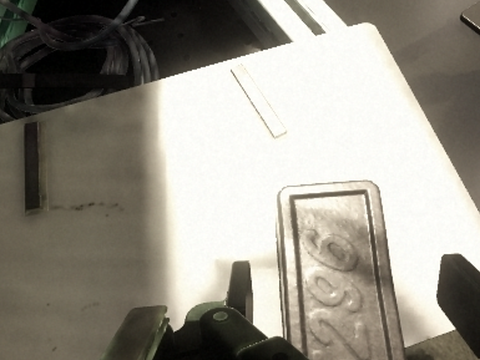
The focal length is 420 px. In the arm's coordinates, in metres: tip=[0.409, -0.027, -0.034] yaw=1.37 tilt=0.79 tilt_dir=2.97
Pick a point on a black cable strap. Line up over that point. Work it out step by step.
Black cable strap: at (62, 81)
Going straight down, the gripper lands at: (336, 281)
Error right in the picture ~ -0.169 m
Error up in the picture ~ 0.166 m
Picture right, in the arm's axes = (cos(yaw), sin(yaw)) = (cos(1.37), sin(1.37)) = (0.199, 0.980)
Picture up, in the arm's axes = (-sin(yaw), cos(yaw)) = (-0.980, 0.199)
Move = error right * picture right + error up * picture up = -0.169 * (0.199, 0.980) + 0.166 * (-0.980, 0.199) = (-0.196, -0.133) m
Goal = tip + move = (0.409, -0.027) + (-0.196, -0.133) = (0.213, -0.160) m
Length of the move = sqrt((-0.196)**2 + (-0.133)**2) = 0.237 m
Already lined up (within 0.02 m)? 0.237 >= 0.02, so no
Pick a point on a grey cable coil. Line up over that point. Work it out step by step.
Grey cable coil: at (9, 54)
Going straight down, the gripper lands at: (336, 281)
Error right in the picture ~ -0.219 m
Error up in the picture ~ 0.201 m
Picture right, in the arm's axes = (cos(yaw), sin(yaw)) = (cos(1.37), sin(1.37)) = (0.199, 0.980)
Picture up, in the arm's axes = (-sin(yaw), cos(yaw)) = (-0.980, 0.199)
Move = error right * picture right + error up * picture up = -0.219 * (0.199, 0.980) + 0.201 * (-0.980, 0.199) = (-0.241, -0.175) m
Goal = tip + move = (0.409, -0.027) + (-0.241, -0.175) = (0.168, -0.202) m
Length of the move = sqrt((-0.241)**2 + (-0.175)**2) = 0.298 m
Already lined up (within 0.02 m)? 0.298 >= 0.02, so no
